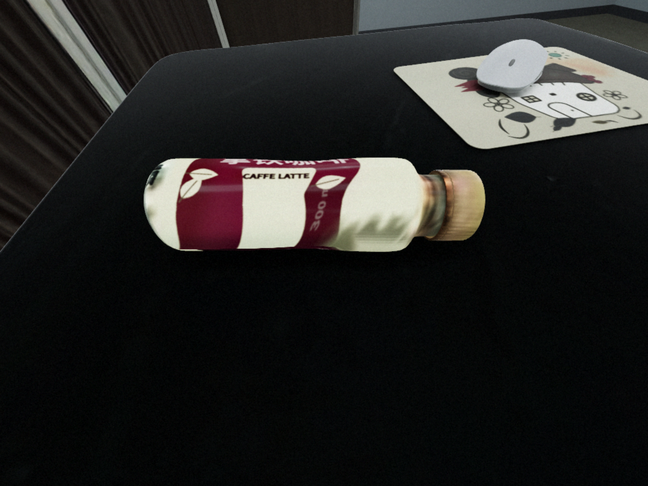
What does the latte bottle @ [205, 213] measure across? Measure in millimetres. Digits only. -> 48
Say the depth of the latte bottle @ [205, 213]. Measure in millimetres. Digits only. -> 113
I'd like the distance from the camera to the white mouse @ [503, 75]. Measure in millimetres. Digits only. -> 248
Looking at this picture, how long is the latte bottle @ [205, 213]? Measure in millimetres. Digits only. -> 152
